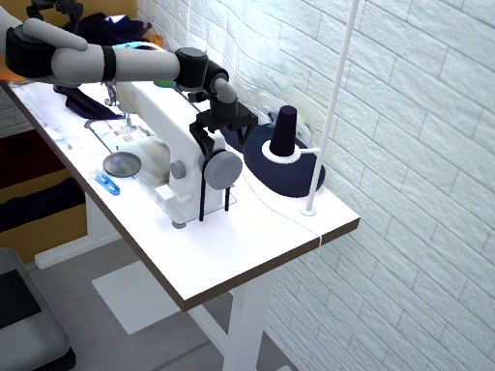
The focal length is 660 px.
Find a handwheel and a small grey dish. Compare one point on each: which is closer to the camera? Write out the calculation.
Handwheel: at (218, 178), depth ~ 146.2 cm
Small grey dish: at (119, 165), depth ~ 170.8 cm
Depths: 146.2 < 170.8
Closer to the camera: handwheel
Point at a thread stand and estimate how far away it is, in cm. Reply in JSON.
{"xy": [312, 212], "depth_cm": 164.5}
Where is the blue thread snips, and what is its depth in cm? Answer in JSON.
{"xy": [107, 188], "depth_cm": 162.5}
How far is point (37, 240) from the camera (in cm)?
237.3
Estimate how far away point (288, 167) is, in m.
1.654
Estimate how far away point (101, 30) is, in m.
2.136
